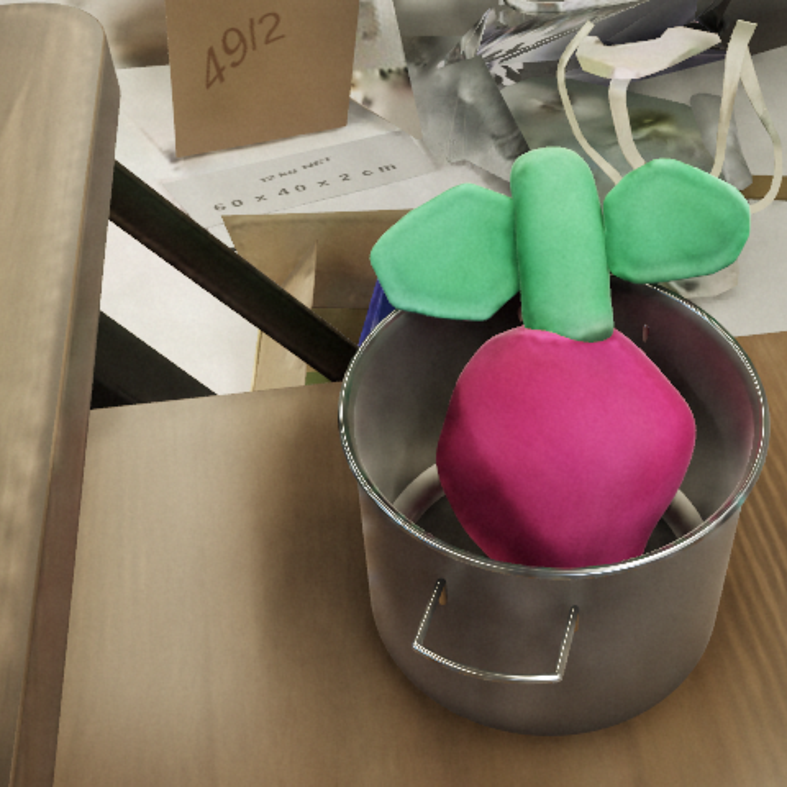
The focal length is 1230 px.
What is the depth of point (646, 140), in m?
1.657
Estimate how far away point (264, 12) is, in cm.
148.0
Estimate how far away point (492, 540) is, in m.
0.289
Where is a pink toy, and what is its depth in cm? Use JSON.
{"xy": [561, 461], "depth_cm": 27.1}
